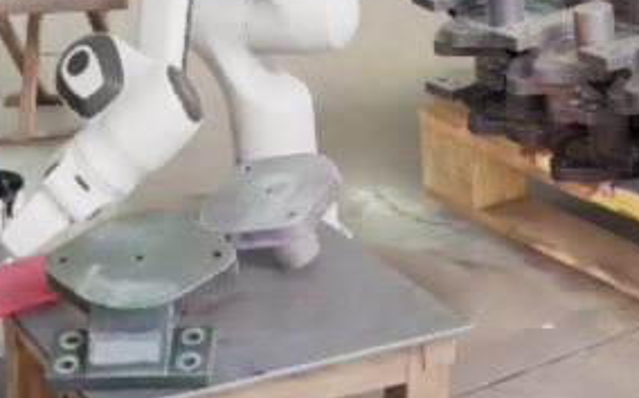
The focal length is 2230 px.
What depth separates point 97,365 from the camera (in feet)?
6.350

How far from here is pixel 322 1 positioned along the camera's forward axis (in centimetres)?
282.1

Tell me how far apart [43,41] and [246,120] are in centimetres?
128.3

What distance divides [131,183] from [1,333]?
50.4 cm

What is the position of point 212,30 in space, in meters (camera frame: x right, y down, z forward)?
(-0.138, -0.217, 2.875)

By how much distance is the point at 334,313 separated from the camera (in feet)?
6.760

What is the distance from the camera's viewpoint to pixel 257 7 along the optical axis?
9.322 feet

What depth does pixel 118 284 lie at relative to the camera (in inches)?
78.14

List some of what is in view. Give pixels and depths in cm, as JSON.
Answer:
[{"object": "wooden furniture", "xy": [363, 320], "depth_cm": 204.1}, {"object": "grey bracket", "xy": [131, 261], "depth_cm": 200.7}]

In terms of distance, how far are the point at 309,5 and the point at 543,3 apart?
0.383m

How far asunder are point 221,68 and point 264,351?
3.125 ft

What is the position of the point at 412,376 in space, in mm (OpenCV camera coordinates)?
(85, 161, 2030)

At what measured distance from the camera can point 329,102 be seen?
364.0cm

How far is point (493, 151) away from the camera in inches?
118.52

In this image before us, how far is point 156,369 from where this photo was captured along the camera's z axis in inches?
75.86
